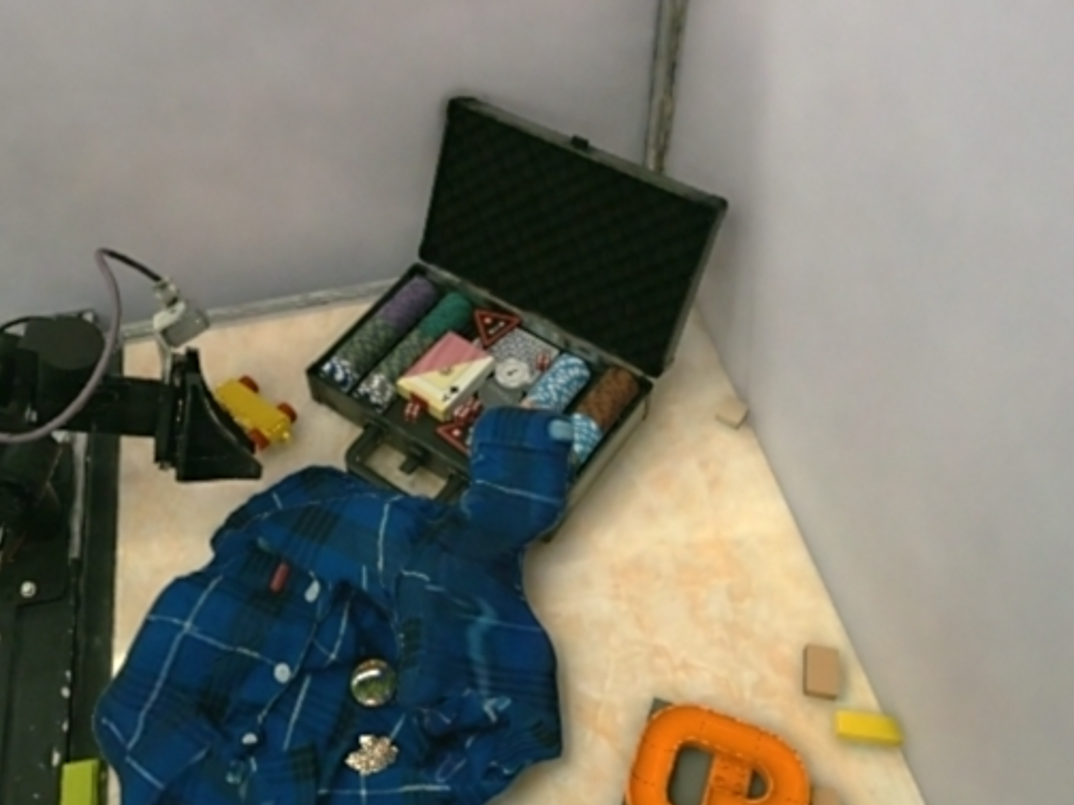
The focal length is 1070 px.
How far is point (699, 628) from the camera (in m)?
1.036
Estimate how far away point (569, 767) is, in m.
0.963
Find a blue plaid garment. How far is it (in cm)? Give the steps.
Pixel: (274, 733)
Opposite edges: (96, 741), (526, 600)
Apparent size = sqrt((526 - 96)**2 + (741 - 600)**2) = 453 px
Real size ~ 41.4 cm
Distance from the camera = focal length * real size / apparent size = 1070 * 41.4 / 453 = 97.8 cm
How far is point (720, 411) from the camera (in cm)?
118.0
